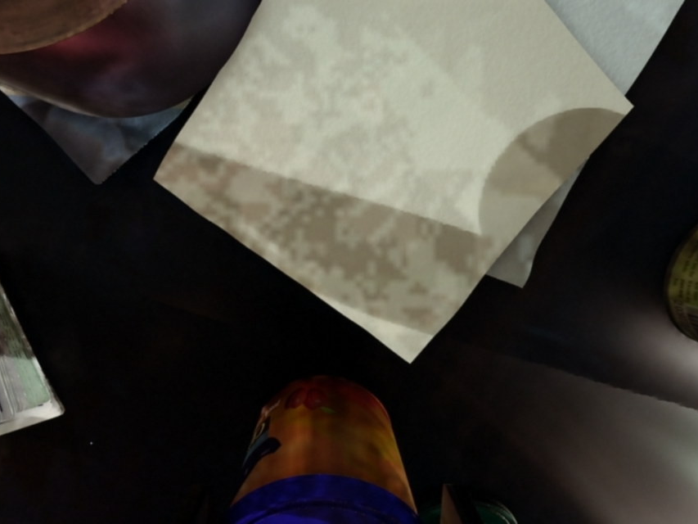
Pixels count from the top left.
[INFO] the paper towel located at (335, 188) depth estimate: 4.8 inches
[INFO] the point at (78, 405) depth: 5.2 inches
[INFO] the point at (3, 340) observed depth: 4.5 inches
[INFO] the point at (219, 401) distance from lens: 5.5 inches
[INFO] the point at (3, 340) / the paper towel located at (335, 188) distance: 7.7 inches
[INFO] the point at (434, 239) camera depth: 5.1 inches
